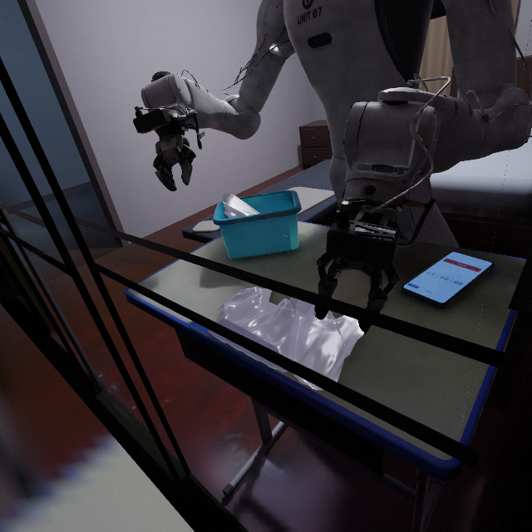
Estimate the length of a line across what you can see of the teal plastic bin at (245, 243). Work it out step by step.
True size ≈ 16.6 cm
Edge pixels: (221, 231), (297, 219)
Size in the image = √((297 − 221)² + (231 − 219)²) = 77 px
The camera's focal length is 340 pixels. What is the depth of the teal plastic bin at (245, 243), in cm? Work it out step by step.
Distance = focal length × true size ÷ size in the image = 340 × 16.6 ÷ 77 = 73.3 cm
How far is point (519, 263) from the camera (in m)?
0.594
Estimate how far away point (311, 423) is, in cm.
55.4
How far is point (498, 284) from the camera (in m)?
0.554
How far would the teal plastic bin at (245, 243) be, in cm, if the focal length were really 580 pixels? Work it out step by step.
Distance = focal length × true size ÷ size in the image = 580 × 16.6 ÷ 77 = 125.0 cm
